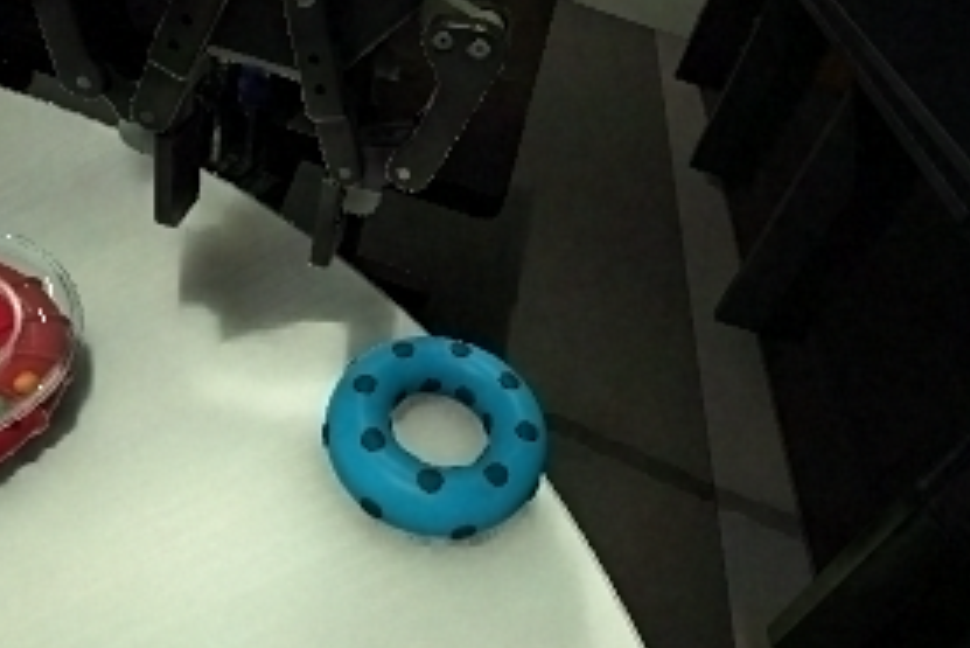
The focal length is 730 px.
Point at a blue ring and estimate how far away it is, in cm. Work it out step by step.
Position in the image: (499, 488)
Opposite edges: (323, 437), (546, 437)
Size in the image = 546 - 323 = 223 px
Physical size ≈ 9.2 cm
Distance = focal length * physical size / size in the image = 730 * 9.2 / 223 = 30.1 cm
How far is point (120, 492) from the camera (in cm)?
26.7
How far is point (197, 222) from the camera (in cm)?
38.8
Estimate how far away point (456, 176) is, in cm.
54.1
